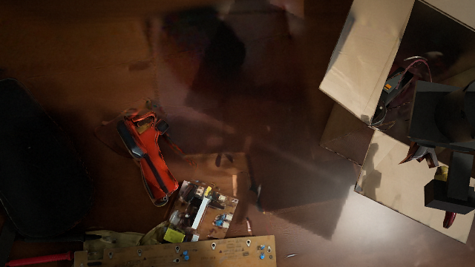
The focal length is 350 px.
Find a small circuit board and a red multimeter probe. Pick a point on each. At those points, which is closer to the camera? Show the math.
Small circuit board: pixel (215, 213), depth ≈ 64.6 cm
Red multimeter probe: pixel (70, 256), depth ≈ 57.8 cm
Compare the depths: 57.8 < 64.6
Closer: red multimeter probe
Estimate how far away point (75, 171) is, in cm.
58.5
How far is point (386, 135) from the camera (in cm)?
54.7
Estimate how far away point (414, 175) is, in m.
0.542
